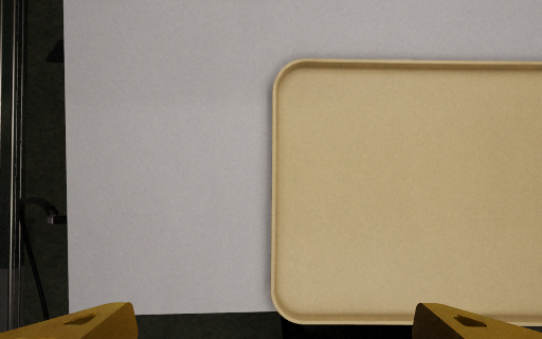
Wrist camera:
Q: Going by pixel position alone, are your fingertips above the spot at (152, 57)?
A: no
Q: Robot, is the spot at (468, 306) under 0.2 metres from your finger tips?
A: no
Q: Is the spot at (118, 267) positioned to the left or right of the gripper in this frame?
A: left
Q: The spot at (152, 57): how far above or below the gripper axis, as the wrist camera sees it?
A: 0.061 metres up
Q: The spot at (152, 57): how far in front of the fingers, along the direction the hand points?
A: 0.276 metres
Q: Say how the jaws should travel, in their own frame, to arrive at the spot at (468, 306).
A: 0.200 metres right, 0.178 metres down, 0.188 metres forward
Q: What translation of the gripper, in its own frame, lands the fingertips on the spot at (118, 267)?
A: 0.161 metres left, 0.141 metres down, 0.197 metres forward
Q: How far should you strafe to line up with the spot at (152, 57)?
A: 0.127 metres left
